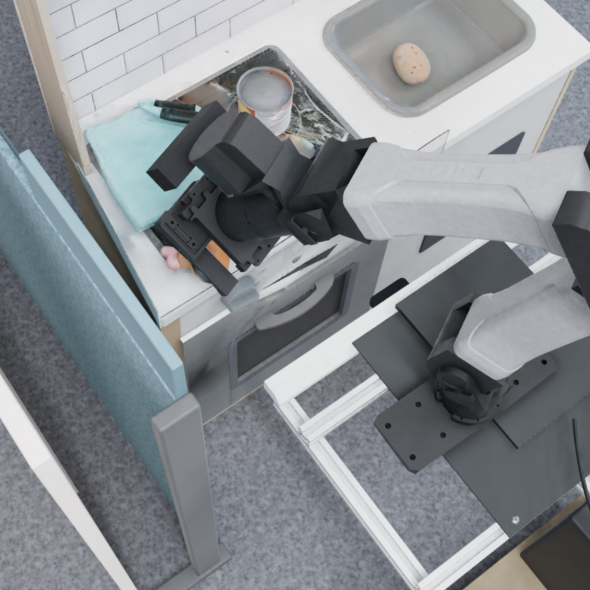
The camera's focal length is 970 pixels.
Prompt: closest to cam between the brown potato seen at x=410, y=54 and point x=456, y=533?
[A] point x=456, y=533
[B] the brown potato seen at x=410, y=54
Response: B

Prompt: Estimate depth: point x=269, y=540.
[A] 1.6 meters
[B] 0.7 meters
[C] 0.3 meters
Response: A

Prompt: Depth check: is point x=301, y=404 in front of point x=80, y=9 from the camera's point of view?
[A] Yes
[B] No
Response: B

